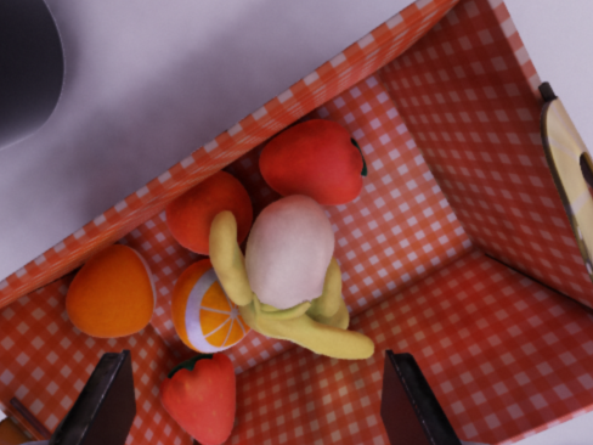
The direct distance between the strawberry at (208, 401) and the black pot at (21, 35) works out to 0.211 m.
To fit around the strawberry at (208, 401), the fingers should spread 0.044 m.
The breadth of the plush orange at (125, 300) is about 0.046 m.
In the real scene, the plush orange at (125, 300) and the banana toy at (289, 238) are separated by 0.100 m, point to point.
In terms of distance to the camera, between the black pot at (21, 35) and the plush orange at (125, 300) the larger belongs to the plush orange.
